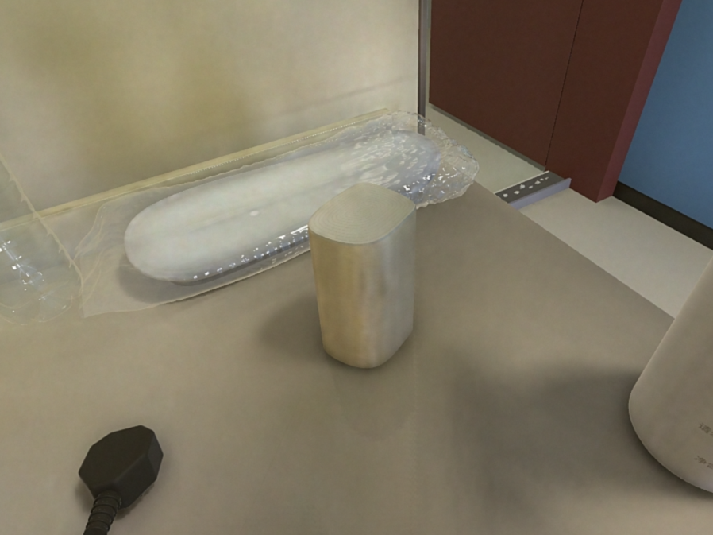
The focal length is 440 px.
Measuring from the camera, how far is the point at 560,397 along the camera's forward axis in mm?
255

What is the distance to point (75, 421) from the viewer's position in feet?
0.884

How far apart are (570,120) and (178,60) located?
5.551ft

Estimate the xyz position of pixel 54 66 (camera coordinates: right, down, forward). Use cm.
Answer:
(-21.4, -14.2, 31.3)

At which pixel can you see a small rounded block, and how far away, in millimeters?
(370, 238), 215 millimeters

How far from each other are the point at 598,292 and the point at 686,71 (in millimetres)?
1475

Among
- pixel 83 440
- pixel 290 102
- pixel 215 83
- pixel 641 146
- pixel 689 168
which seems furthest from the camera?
pixel 641 146

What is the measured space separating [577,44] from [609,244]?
706mm

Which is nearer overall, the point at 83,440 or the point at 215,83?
the point at 83,440

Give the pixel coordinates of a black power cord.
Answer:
(139, 459)

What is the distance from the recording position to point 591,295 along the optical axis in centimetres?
30.9

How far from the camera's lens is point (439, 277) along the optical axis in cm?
33.4

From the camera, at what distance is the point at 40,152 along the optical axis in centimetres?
34.0

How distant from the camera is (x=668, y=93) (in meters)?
1.419

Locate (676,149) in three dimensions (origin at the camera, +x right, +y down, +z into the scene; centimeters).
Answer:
(106.2, -39.3, 146.4)

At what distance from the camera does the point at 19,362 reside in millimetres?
308

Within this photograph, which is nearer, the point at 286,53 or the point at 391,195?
the point at 391,195

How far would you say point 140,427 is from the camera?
242 millimetres

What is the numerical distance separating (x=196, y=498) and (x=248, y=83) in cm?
31.5
